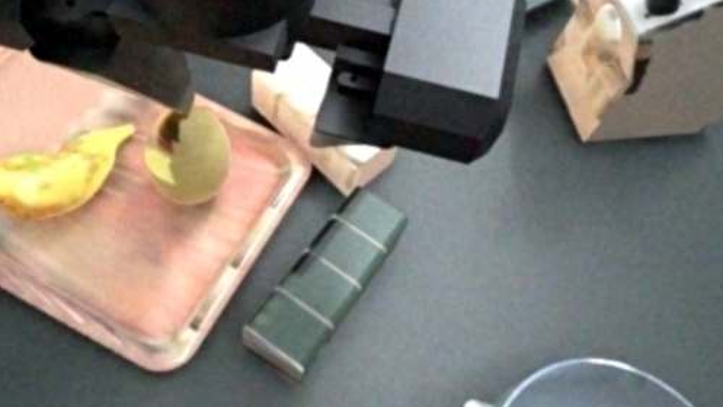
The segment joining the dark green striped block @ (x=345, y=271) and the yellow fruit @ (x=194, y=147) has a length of 96 millimeters.
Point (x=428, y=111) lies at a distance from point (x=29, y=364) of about 234 millimeters.
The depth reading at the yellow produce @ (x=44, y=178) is 283 millimeters.
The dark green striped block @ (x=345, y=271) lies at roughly 286 millimeters from the camera.
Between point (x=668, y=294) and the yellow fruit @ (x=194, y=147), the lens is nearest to the yellow fruit @ (x=194, y=147).
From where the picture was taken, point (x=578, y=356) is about 325 millimeters away.
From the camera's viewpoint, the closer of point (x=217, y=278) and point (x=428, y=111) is point (x=428, y=111).
